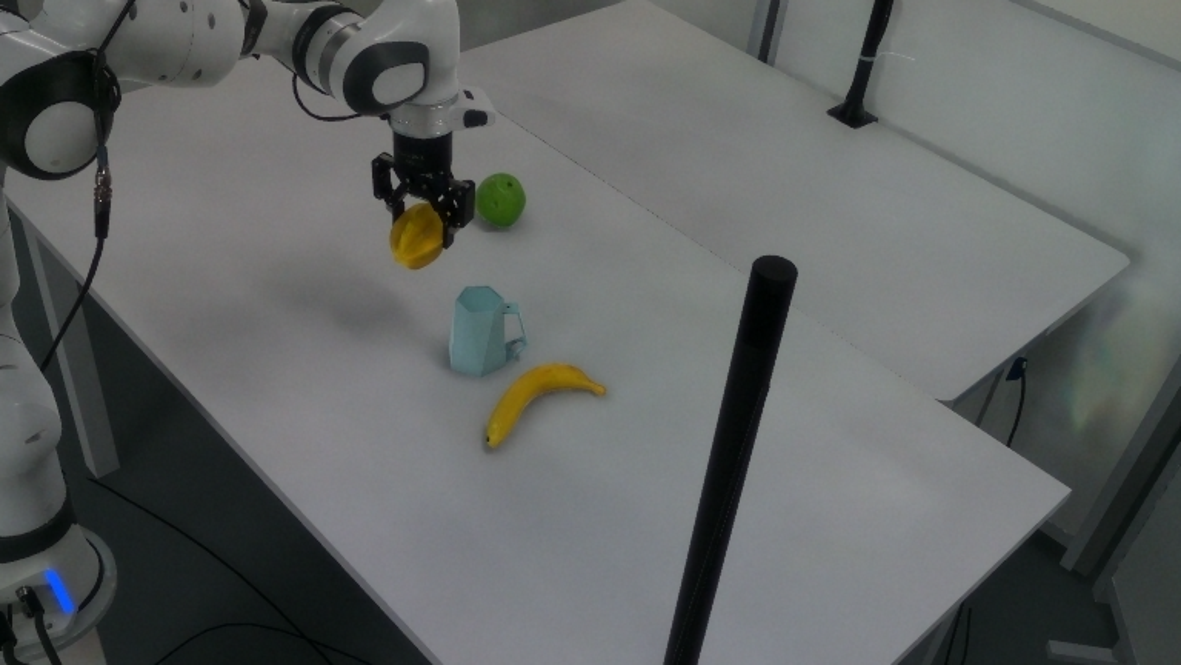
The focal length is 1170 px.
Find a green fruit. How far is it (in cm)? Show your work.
Location: (505, 205)
Edges: (482, 181), (519, 218)
Apparent size = √((519 − 482)² + (218 − 181)²) = 52 px
True size ≈ 8.2 cm
Depth = focal length × true size / apparent size = 1170 × 8.2 / 52 = 184.5 cm
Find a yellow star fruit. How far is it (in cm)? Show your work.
Location: (425, 227)
Edges: (390, 235), (442, 235)
Apparent size = 442 − 390 = 52 px
True size ≈ 6.9 cm
Depth = focal length × true size / apparent size = 1170 × 6.9 / 52 = 155.2 cm
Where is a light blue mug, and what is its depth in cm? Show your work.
Location: (471, 344)
Edges: (488, 286), (488, 374)
Apparent size = 374 − 286 = 88 px
True size ≈ 12.1 cm
Depth = focal length × true size / apparent size = 1170 × 12.1 / 88 = 160.9 cm
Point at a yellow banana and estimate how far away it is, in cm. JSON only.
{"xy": [549, 374], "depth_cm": 158.1}
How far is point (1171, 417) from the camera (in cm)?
211.6
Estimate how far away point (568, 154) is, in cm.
206.6
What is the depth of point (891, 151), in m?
2.19
